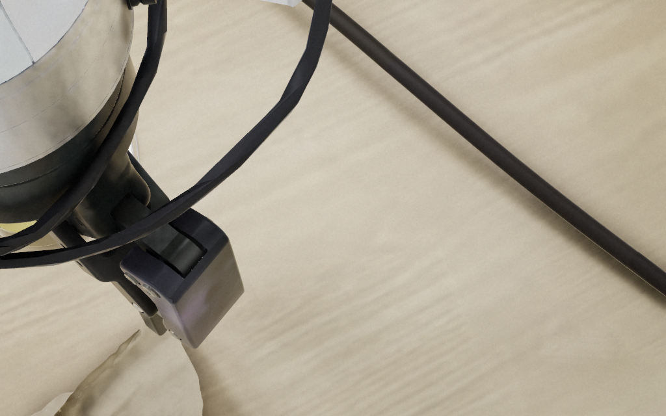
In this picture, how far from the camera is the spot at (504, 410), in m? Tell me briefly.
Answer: The camera depth at the spot at (504, 410) is 0.676m.
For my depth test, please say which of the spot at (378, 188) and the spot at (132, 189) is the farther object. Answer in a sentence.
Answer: Ranking the spot at (378, 188) and the spot at (132, 189) by depth, the farther comes out as the spot at (378, 188).
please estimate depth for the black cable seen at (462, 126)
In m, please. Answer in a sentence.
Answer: The camera depth at the black cable seen at (462, 126) is 0.703m.
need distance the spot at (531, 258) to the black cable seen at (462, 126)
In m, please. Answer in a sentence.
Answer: The spot at (531, 258) and the black cable seen at (462, 126) are 0.065m apart.
